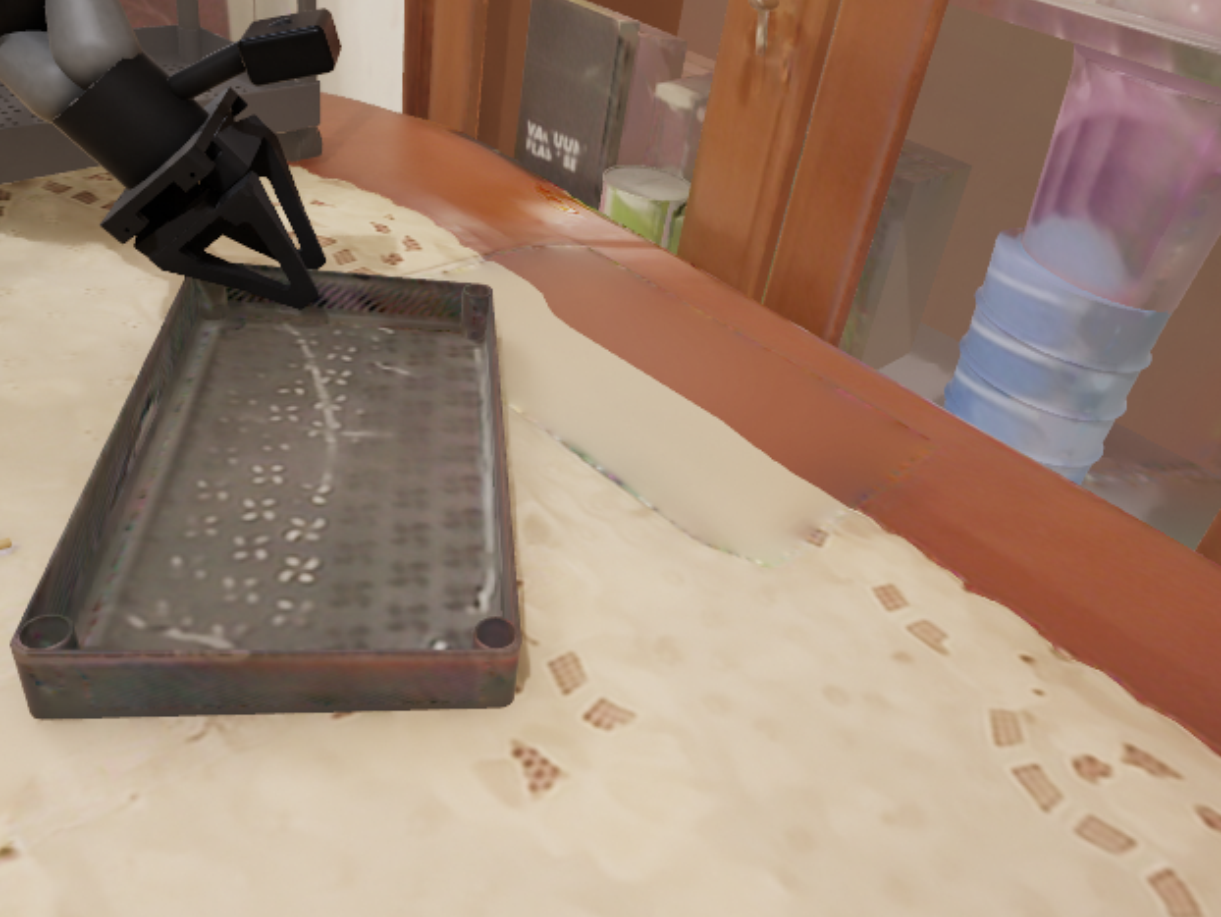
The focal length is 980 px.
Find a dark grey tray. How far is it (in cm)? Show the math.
Pixel: (391, 588)
Edges: (78, 497), (507, 486)
Span in the image = √((507 - 78)² + (497 - 486)²) = 429 px
Real span ≈ 17.6 cm
Depth = focal length × real span / span in the image = 980 × 17.6 / 429 = 40.2 cm
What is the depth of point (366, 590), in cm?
40.0
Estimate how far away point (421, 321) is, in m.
0.584
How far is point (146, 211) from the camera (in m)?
0.508
